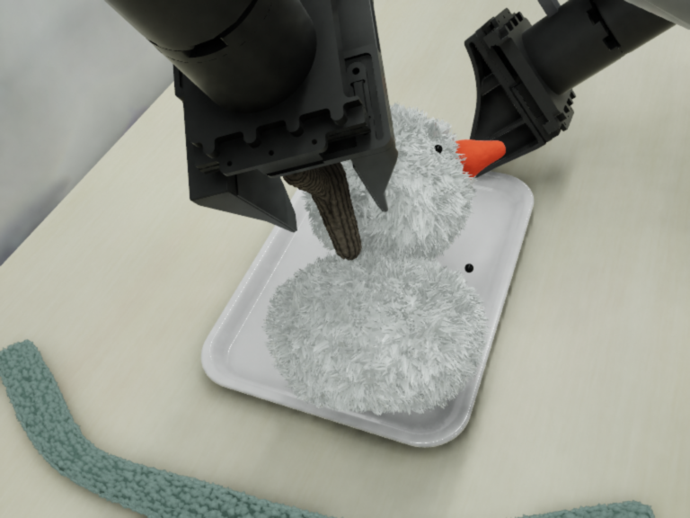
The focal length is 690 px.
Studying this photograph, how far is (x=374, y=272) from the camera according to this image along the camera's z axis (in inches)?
14.40

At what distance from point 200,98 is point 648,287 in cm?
36.8

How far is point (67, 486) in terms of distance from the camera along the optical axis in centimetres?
45.4

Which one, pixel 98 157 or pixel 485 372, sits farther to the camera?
pixel 98 157

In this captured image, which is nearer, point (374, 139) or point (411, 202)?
point (374, 139)

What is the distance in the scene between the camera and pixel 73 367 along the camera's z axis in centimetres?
51.6

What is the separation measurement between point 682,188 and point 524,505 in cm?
31.6

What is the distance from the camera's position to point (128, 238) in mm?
600

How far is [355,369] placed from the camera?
351 millimetres

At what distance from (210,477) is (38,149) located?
367mm

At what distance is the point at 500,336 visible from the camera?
49.9cm

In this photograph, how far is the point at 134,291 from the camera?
0.560m

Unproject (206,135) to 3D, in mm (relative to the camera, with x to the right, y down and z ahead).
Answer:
(-61, -55, 305)

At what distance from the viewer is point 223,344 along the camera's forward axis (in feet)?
1.666

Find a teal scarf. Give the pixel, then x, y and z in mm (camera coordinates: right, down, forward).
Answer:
[170,491], at (-107, 143, 424)

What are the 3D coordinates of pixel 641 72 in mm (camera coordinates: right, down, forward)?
(296, -186, 688)

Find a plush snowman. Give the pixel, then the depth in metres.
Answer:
(341, 338), 0.349 metres

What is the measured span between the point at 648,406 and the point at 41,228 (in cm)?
51.4

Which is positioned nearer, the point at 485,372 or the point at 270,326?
the point at 270,326
